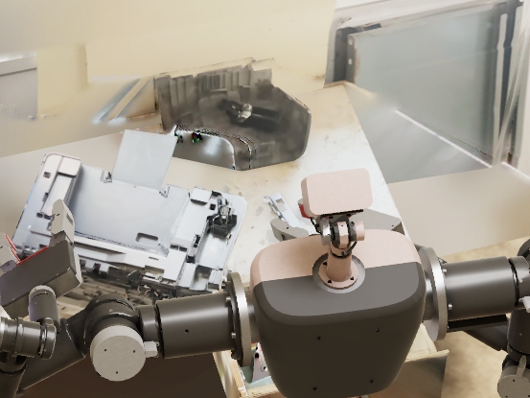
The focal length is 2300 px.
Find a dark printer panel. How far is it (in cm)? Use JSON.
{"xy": [230, 126], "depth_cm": 482.4}
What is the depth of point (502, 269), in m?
4.038
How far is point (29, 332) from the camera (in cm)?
386.0
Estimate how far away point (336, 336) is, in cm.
395.6
